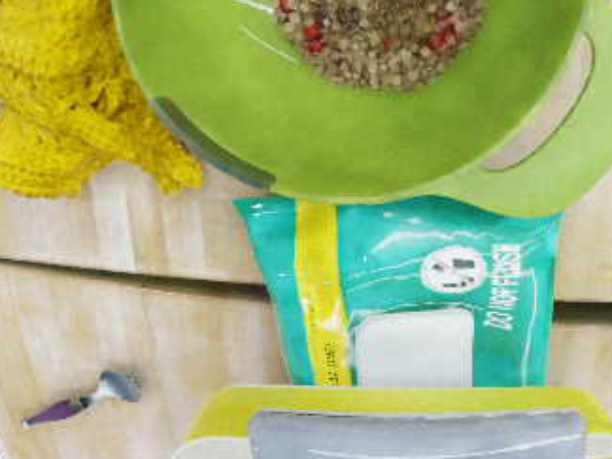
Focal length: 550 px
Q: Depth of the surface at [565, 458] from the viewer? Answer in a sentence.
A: The picture puts the surface at [565, 458] at a depth of 11.6 centimetres.
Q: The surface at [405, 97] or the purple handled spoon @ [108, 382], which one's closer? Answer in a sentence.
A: Comparing the purple handled spoon @ [108, 382] with the surface at [405, 97], the nearer to the camera is the surface at [405, 97].
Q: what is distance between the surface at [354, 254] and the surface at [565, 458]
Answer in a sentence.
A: The actual distance between the surface at [354, 254] and the surface at [565, 458] is close to 15.9 centimetres.
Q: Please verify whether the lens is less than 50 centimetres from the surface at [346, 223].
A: yes
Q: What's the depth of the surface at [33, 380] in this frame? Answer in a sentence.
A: The camera is separated from the surface at [33, 380] by 41.6 centimetres.
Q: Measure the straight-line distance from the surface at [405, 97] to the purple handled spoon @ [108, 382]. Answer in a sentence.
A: As the crow flies, the surface at [405, 97] to the purple handled spoon @ [108, 382] is 29.9 centimetres.
